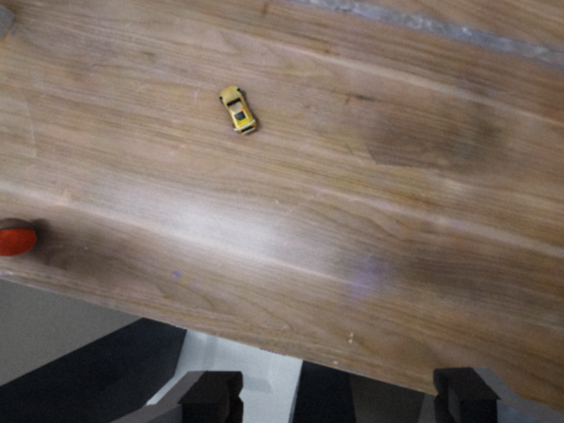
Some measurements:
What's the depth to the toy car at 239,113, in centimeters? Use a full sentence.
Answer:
The z-distance from the camera to the toy car at 239,113 is 37.4 centimeters.
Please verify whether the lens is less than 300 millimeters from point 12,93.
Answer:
no
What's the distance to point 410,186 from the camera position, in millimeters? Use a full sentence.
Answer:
Point 410,186 lies at roughly 342 millimeters from the camera.
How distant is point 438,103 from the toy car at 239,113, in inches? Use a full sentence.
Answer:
The estimated distance from point 438,103 to the toy car at 239,113 is 10.4 inches.
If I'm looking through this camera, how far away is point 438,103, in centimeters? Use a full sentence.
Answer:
Point 438,103 lies at roughly 34.2 centimeters from the camera.
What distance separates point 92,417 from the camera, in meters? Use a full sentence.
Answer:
Point 92,417 sits 0.587 meters from the camera.
